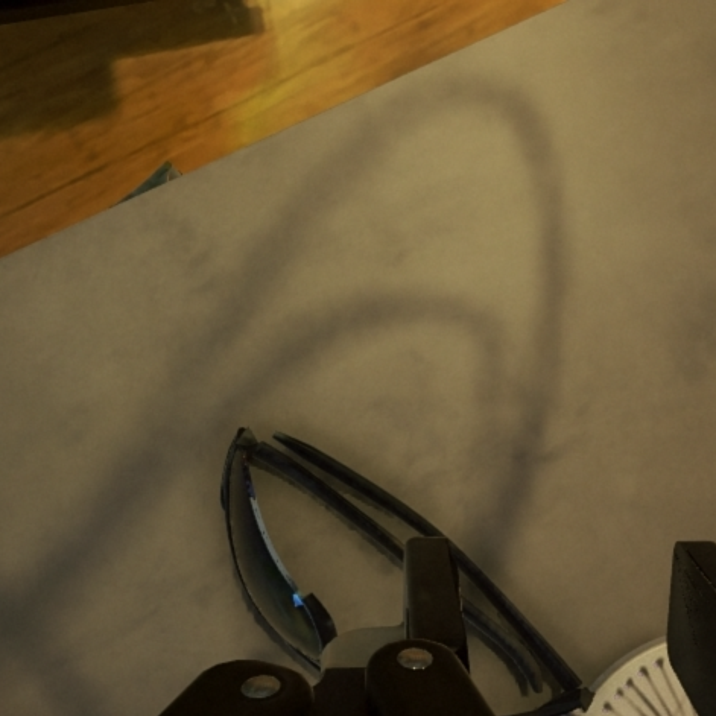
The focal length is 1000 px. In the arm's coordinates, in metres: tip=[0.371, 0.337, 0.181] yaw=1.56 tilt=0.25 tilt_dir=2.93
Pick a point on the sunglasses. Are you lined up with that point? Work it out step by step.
Sunglasses: pixel (295, 627)
Spot straight below the gripper: (442, 483)
Gap right in the image ~ -0.046 m
Gap up in the image ~ -0.038 m
Image right, in the arm's axes = (cos(yaw), sin(yaw)) = (cos(1.56), sin(1.56)) = (0.011, 1.000)
Image up, in the arm's axes = (-sin(yaw), cos(yaw)) = (-1.000, 0.011)
Move = gap right * image right + gap up * image up = -0.046 * (0.011, 1.000) + (-0.038) * (-1.000, 0.011) = (0.037, -0.046) m
Target = tip + move = (0.371, 0.337) + (0.037, -0.046) = (0.408, 0.291) m
Distance to move = sqrt(0.037**2 + (-0.046)**2) = 0.059 m
Lined up (within 0.02 m)? 0.059 >= 0.02, so no
